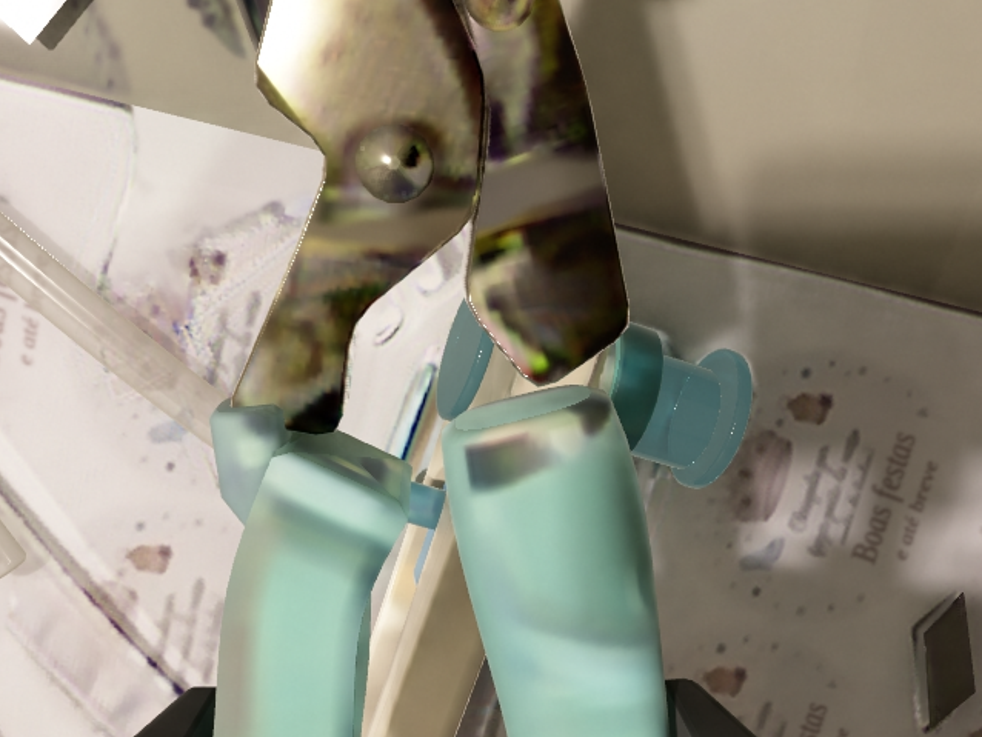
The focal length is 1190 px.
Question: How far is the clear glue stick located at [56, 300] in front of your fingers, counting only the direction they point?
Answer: 72 mm.

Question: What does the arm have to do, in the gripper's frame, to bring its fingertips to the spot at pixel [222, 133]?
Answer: 32 mm to the left, 36 mm up, 88 mm forward.

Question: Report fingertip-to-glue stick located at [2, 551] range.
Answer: 93 mm.

